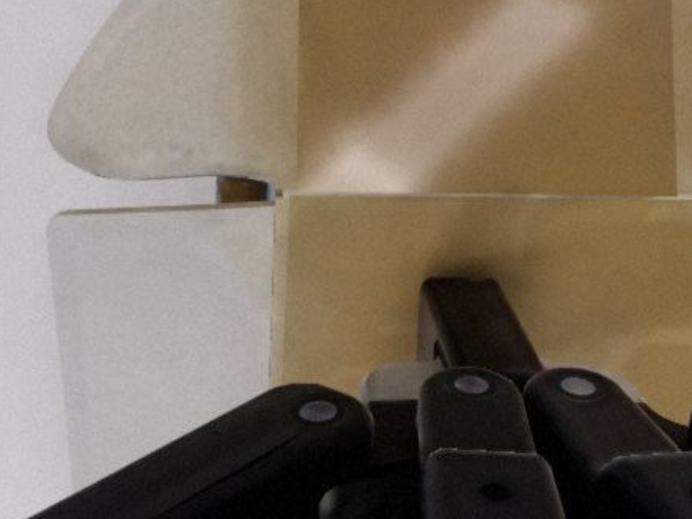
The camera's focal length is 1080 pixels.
Operator: Need depth of the spot at x=554, y=387 from the camera.
Robot: Depth: 127mm.
Operator: Tell which is farther away: the spot at x=49, y=173 or the spot at x=584, y=110.
Robot: My answer is the spot at x=49, y=173.
Operator: How far is the spot at x=98, y=274 to the spot at x=554, y=387?
Robot: Looks like 77mm.
Operator: distance from the spot at x=633, y=414 to the spot at x=49, y=173?
Robot: Just about 160mm.
Operator: Is the spot at x=98, y=274 nearer than 100mm to the camera or not? (yes/no)
Robot: No
